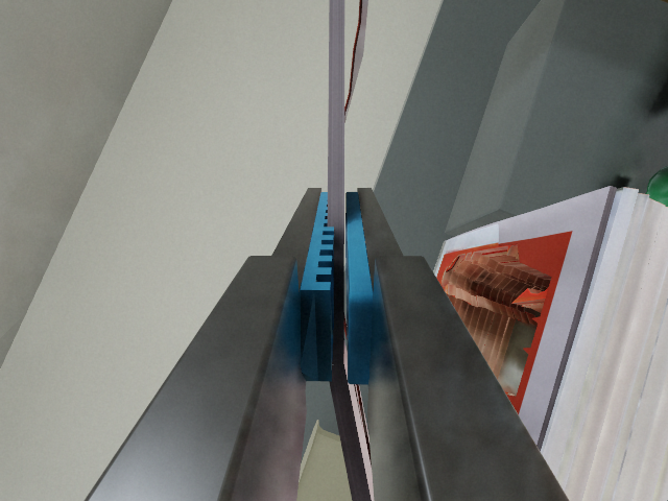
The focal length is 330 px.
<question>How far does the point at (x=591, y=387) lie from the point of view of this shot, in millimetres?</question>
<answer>I'd say 246 millimetres.</answer>
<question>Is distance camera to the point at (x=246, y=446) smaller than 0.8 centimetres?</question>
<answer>No</answer>
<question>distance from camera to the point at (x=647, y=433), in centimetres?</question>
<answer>Close to 24.6 centimetres.</answer>
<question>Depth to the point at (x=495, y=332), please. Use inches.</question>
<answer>Maybe 23.0 inches.</answer>
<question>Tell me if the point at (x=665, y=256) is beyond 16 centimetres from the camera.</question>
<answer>Yes</answer>
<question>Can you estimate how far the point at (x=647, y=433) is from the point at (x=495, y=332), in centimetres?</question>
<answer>Approximately 34.2 centimetres.</answer>
